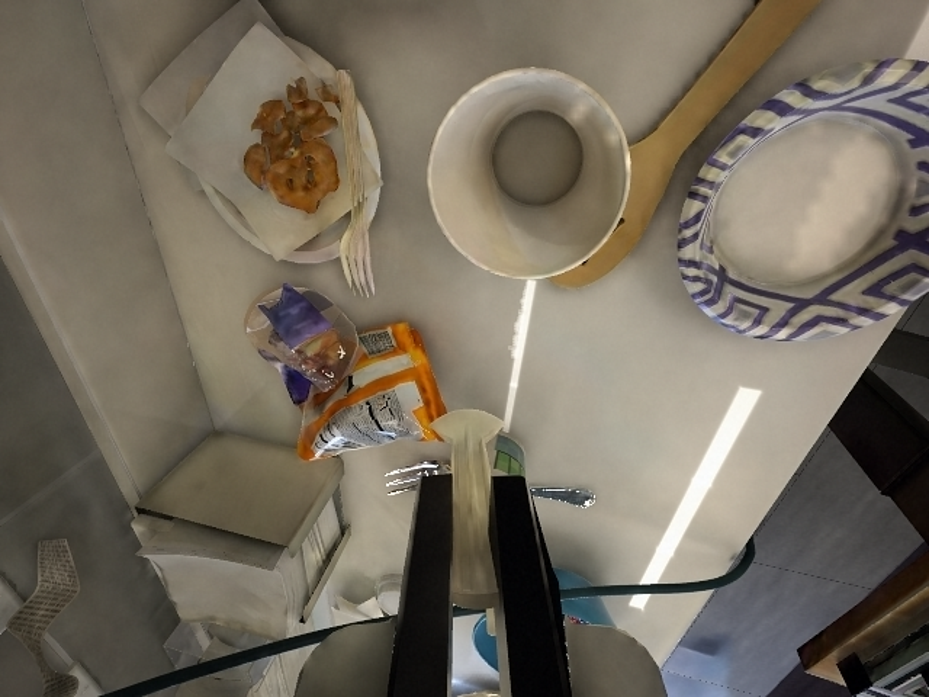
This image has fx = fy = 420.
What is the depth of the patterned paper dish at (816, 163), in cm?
24.0
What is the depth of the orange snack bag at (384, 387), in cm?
36.6
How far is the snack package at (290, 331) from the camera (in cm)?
36.3
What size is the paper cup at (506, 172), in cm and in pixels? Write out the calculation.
Real size: about 9.0 cm
Opposite edges: (426, 172), (631, 172)
Size in pixels = 631 - 426 = 205 px
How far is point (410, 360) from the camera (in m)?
0.360
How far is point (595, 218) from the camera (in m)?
0.211
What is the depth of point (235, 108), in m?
0.284
